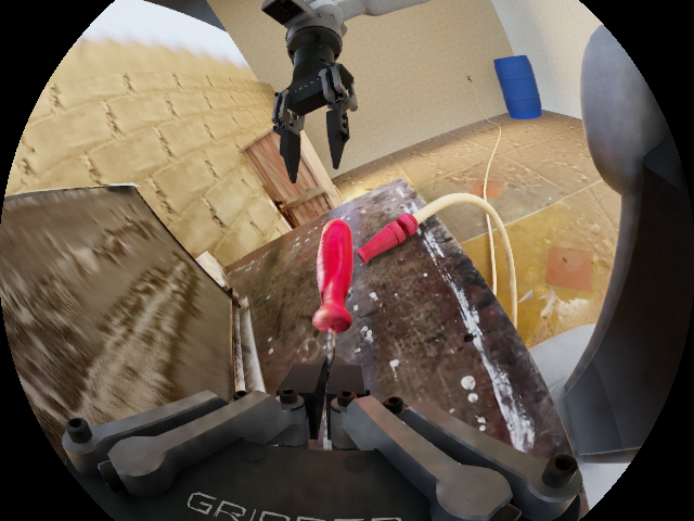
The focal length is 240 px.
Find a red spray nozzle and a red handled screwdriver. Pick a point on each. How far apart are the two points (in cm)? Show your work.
Red spray nozzle: at (408, 224), depth ≈ 32.9 cm
Red handled screwdriver: at (337, 274), depth ≈ 14.8 cm
Offset in the image plane ≈ 11.0 cm
Depth offset = 32.9 − 14.8 = 18.1 cm
Distance = √(offset in the image plane² + depth offset²) = √(11.0² + 18.1²) = 21.2 cm
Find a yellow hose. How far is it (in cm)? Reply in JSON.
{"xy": [446, 202], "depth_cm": 34.1}
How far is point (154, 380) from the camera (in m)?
0.124
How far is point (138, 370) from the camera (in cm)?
11.5
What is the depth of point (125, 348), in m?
0.116
